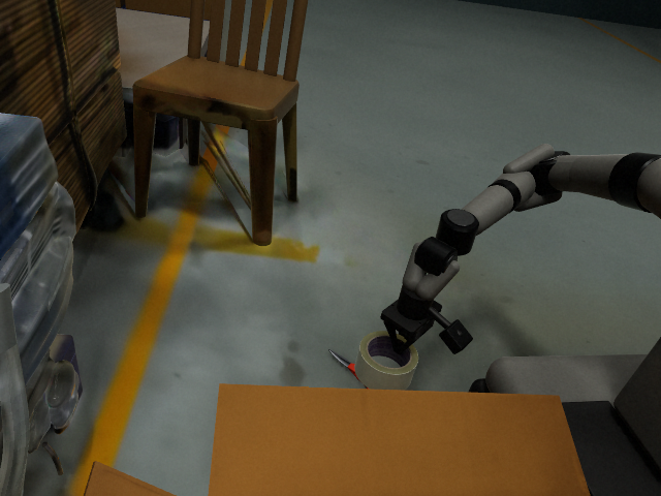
how far away is the brown wooden furniture located at (x=262, y=103) from the camera in this shot
Use cm. Round it.
=> 137 centimetres
How far away does the point at (x=82, y=2) sit from the point where this was shot? Use cm. Round it.
=> 123 centimetres
which is nearer, the point at (x=25, y=258) or the point at (x=55, y=135)
=> The point at (x=25, y=258)
How far does the camera sit from the point at (x=560, y=160)? Use cm. Round it.
=> 96 centimetres
Say the depth of the point at (x=5, y=99). Use cm. Round it.
=> 91 centimetres
Not the pixel distance, the real one: how far is the brown wooden furniture located at (x=262, y=103) from the point at (x=82, y=2)? Use cm. Round it.
=> 48 centimetres
Okay, the point at (x=308, y=474) versus the point at (x=50, y=103): which one's closer to the camera?
=> The point at (x=308, y=474)
